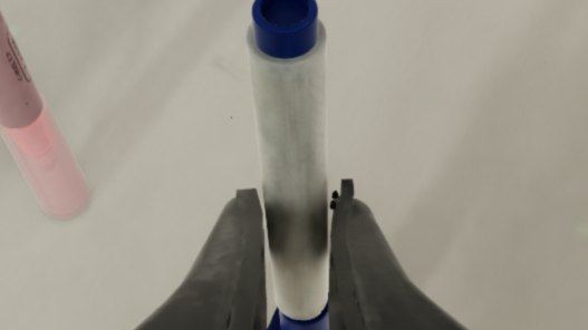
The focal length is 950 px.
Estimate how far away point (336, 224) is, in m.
0.126
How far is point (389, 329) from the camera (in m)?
0.092
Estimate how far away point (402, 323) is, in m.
0.093
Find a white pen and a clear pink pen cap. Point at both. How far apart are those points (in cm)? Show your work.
White pen: at (289, 207), depth ≈ 13.3 cm
Clear pink pen cap: at (45, 162), depth ≈ 22.7 cm
Offset in the image plane ≈ 6.1 cm
Depth offset = 22.7 - 13.3 = 9.4 cm
Straight-line distance = sqrt(offset in the image plane^2 + depth offset^2) = sqrt(6.1^2 + 9.4^2) = 11.2 cm
